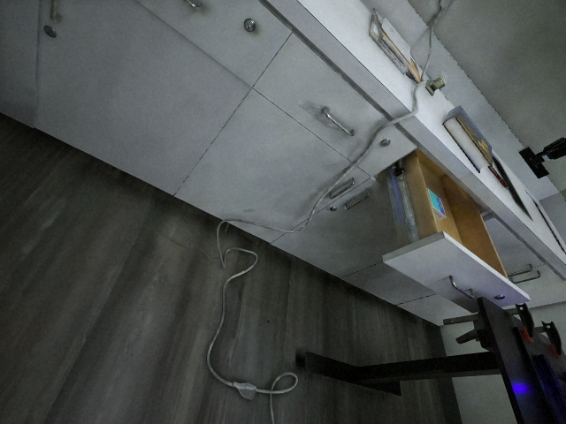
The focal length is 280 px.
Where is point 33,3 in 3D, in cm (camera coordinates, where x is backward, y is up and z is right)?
(-60.2, 44.1, -52.9)

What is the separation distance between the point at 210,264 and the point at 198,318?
0.701 ft

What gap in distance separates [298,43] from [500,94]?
44.46 inches

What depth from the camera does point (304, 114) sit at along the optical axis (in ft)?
2.439

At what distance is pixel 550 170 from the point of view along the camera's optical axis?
152.8 cm

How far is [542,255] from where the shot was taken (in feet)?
3.681

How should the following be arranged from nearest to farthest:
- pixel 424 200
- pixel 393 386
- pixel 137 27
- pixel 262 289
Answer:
pixel 137 27
pixel 424 200
pixel 262 289
pixel 393 386

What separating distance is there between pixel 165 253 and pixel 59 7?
0.746m

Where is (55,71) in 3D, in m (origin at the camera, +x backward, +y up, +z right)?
(-0.725, 0.358, -0.581)

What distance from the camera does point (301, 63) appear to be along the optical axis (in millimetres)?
644

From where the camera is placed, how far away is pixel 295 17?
1.885 feet

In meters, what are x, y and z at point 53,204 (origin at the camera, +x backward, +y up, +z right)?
(-0.909, 0.024, -0.734)

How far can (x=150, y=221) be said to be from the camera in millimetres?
1080

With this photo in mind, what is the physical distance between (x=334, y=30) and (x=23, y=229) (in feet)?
3.293

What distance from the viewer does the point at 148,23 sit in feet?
2.015

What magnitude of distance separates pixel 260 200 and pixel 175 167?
310mm

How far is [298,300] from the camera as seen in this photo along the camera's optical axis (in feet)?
4.418

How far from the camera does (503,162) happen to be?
4.829ft

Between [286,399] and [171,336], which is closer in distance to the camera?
[171,336]

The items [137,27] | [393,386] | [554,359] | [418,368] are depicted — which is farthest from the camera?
[393,386]

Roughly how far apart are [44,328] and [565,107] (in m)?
2.106

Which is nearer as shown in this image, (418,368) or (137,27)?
(137,27)

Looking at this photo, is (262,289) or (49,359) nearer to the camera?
(49,359)
